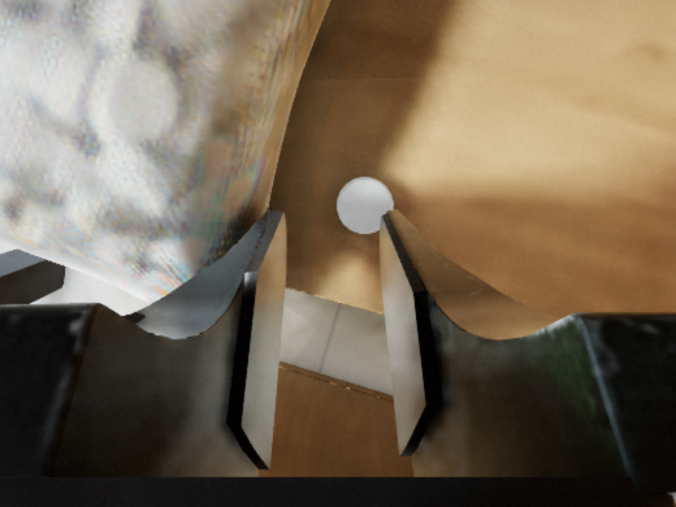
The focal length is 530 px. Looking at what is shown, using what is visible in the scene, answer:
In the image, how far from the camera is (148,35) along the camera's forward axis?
10.6cm

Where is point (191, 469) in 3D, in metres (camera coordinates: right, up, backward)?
(-0.018, -0.027, -0.065)

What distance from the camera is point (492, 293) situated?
9.1 cm

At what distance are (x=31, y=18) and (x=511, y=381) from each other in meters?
0.11

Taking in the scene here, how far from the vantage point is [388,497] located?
32 millimetres

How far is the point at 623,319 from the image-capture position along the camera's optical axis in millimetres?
38

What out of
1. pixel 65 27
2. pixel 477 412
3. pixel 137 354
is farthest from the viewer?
pixel 65 27

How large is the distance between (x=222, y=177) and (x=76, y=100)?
0.117ft

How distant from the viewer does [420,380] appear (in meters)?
0.09

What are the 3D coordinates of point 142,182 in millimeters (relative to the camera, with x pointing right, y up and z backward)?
(-44, 16, -117)

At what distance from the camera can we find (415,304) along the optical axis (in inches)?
3.67

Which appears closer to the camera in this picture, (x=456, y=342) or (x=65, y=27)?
(x=456, y=342)

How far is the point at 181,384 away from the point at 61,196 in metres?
0.08

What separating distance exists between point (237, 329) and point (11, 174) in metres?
0.07

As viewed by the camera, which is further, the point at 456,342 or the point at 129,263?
the point at 129,263

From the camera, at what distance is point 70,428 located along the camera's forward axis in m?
0.04

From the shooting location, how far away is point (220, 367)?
0.264ft

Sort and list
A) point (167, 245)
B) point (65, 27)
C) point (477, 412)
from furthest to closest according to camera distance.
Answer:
point (167, 245), point (65, 27), point (477, 412)

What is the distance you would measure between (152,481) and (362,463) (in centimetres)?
46.1

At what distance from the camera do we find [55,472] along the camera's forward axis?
3.3cm

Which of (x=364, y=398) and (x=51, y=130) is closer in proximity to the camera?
(x=51, y=130)

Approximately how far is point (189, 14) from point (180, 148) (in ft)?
0.09

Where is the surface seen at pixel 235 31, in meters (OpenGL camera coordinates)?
(-0.022, 0.048, -0.114)
